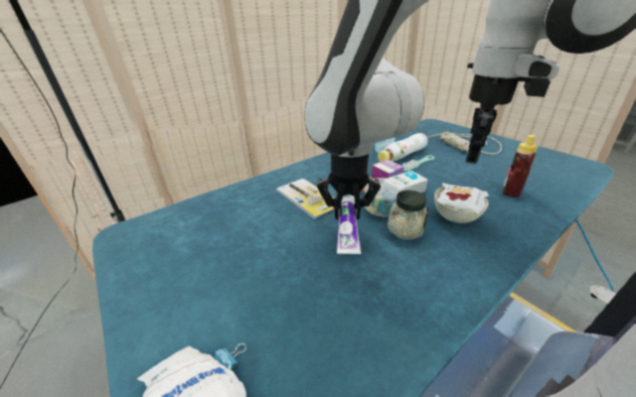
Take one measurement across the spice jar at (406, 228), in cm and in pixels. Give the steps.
True span ≈ 6.3 cm
Edge pixels: (405, 239), (408, 211)
Span in pixels = √((408 - 405)² + (239 - 211)²) = 28 px
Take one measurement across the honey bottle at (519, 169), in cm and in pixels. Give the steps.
True span ≈ 12.3 cm
Edge pixels: (510, 196), (525, 153)
Span in pixels = √((525 - 510)² + (196 - 153)²) = 46 px
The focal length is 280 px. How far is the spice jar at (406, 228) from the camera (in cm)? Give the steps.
Distance = focal length × true span / span in pixels = 280 × 6.3 / 28 = 63.0 cm
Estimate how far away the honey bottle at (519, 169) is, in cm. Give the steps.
Distance = focal length × true span / span in pixels = 280 × 12.3 / 46 = 74.9 cm
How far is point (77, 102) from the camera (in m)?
0.862
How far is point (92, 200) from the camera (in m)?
1.013
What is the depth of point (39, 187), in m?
0.925
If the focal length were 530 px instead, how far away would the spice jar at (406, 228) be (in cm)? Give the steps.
Distance = focal length × true span / span in pixels = 530 × 6.3 / 28 = 119.2 cm
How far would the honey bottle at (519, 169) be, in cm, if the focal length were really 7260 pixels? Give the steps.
Distance = focal length × true span / span in pixels = 7260 × 12.3 / 46 = 1941.3 cm
